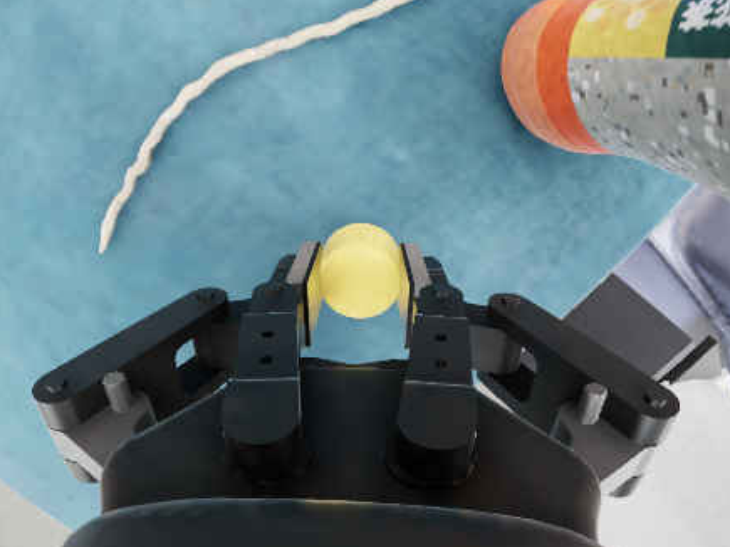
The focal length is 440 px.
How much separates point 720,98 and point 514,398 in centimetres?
8.5

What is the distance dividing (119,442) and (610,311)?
366 millimetres

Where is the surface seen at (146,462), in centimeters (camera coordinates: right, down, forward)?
(-3.5, 3.2, 6.0)

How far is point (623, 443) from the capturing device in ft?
0.235

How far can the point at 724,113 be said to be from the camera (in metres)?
0.060

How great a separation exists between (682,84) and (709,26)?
1.5 centimetres

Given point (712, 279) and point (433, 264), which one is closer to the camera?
point (433, 264)

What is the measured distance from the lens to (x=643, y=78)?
8.4 centimetres

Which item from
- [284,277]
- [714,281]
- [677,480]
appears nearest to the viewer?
[284,277]

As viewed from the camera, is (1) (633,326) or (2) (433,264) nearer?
(2) (433,264)

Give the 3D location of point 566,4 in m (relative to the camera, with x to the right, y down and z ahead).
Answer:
(0.073, -0.093, 0.122)

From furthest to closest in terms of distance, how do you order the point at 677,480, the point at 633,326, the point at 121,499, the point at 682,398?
the point at 633,326 → the point at 682,398 → the point at 677,480 → the point at 121,499

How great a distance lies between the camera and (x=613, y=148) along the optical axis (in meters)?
0.125

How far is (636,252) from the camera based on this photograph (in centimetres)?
45.2

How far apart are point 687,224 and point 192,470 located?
48.0cm

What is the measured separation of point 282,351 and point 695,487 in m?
0.278

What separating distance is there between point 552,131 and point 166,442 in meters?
0.157

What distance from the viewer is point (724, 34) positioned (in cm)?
5.4

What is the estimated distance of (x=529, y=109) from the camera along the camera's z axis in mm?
151

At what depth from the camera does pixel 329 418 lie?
0.074 m

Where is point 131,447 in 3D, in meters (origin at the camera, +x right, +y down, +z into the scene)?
(-0.039, 0.030, 0.063)

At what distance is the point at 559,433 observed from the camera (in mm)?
80

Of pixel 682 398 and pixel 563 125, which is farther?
pixel 682 398
